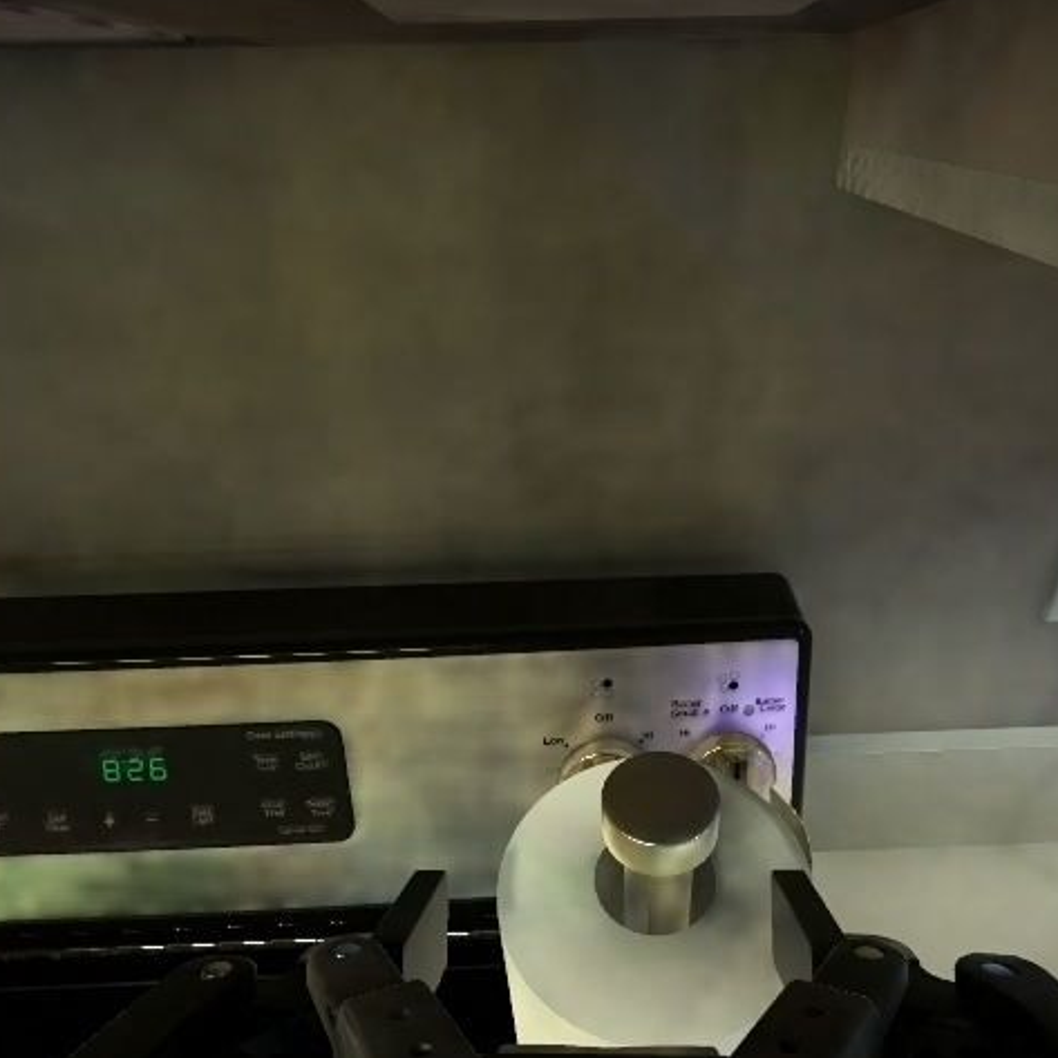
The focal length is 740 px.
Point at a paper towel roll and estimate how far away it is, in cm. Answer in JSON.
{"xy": [652, 808], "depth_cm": 21.5}
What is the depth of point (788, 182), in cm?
36.2
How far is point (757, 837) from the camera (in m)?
0.255
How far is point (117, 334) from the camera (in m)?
0.389
